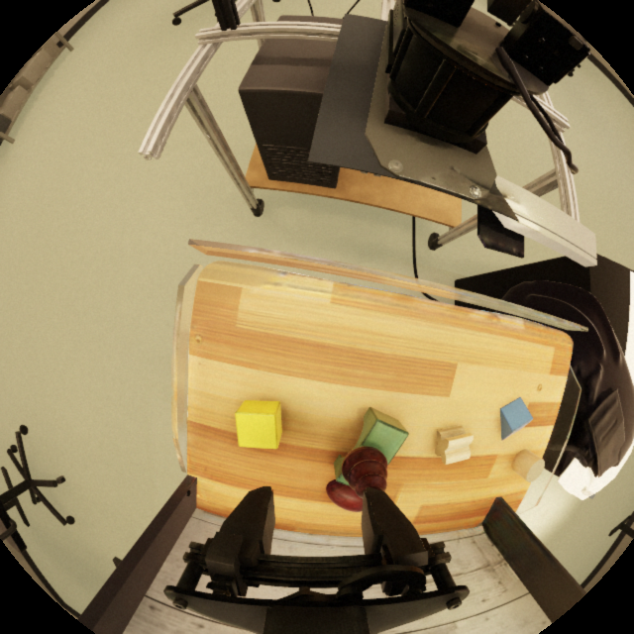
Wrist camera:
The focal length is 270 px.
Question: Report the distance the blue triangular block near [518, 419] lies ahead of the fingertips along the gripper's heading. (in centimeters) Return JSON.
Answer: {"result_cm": 8.2}

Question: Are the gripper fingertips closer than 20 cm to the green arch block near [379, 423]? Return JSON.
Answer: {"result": true}

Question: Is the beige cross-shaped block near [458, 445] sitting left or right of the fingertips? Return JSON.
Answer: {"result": "right"}

